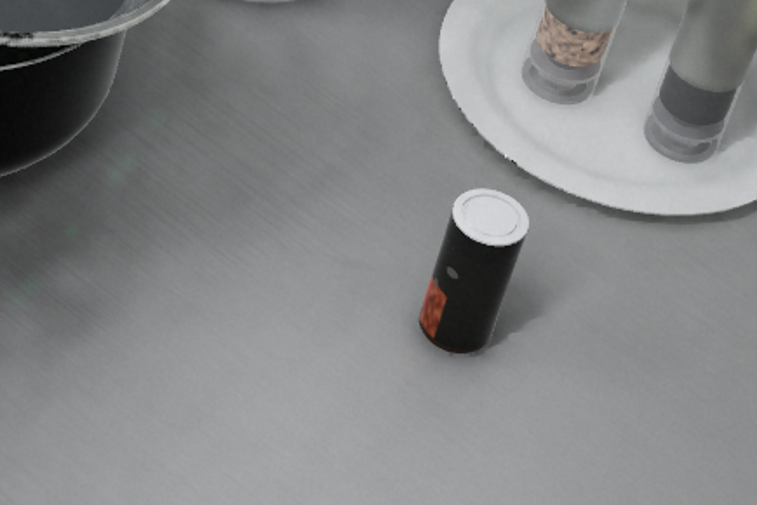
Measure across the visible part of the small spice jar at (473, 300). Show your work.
True size ≈ 4.1 cm
Opposite edges: (428, 286), (500, 309)
Size in the image = √((500 - 428)² + (309 - 286)²) = 76 px
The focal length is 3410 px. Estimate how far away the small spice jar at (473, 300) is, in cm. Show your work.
Depth = focal length · true size / size in the image = 3410 · 4.1 / 76 = 184.0 cm
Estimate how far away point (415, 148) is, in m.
1.969
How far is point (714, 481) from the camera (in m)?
1.813
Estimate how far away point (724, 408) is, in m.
1.854
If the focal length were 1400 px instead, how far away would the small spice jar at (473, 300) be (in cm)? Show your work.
Depth = focal length · true size / size in the image = 1400 · 4.1 / 76 = 75.5 cm
